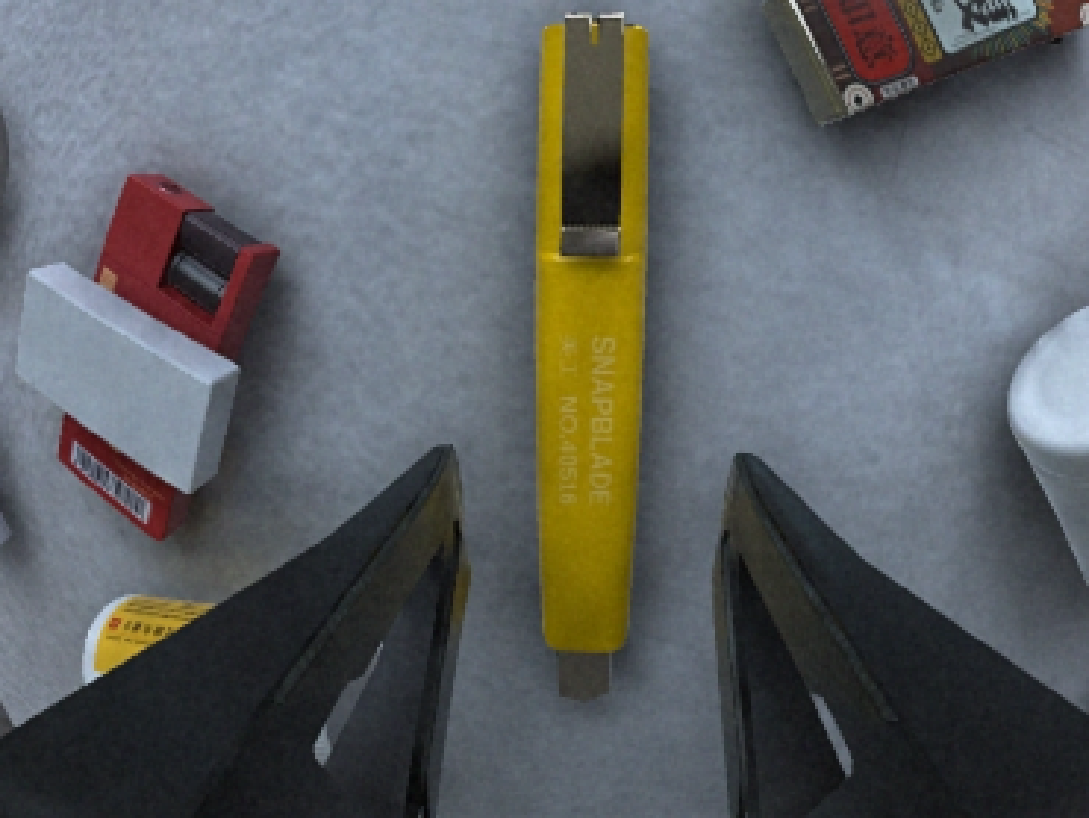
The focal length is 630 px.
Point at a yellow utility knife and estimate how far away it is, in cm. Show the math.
Position in the image: (596, 357)
Edge pixels: (536, 357), (641, 357)
Apparent size = 641 - 536 = 105 px
Actual size ≈ 1.7 cm
Depth = focal length · actual size / apparent size = 630 · 1.7 / 105 = 10.2 cm
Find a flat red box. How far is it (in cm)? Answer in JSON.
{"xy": [186, 272], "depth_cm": 9.8}
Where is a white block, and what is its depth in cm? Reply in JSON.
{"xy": [130, 375], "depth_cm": 8.9}
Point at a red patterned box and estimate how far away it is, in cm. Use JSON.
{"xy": [919, 39], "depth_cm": 8.6}
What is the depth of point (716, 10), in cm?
9.6
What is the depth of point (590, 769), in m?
0.134
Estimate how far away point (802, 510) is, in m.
0.079
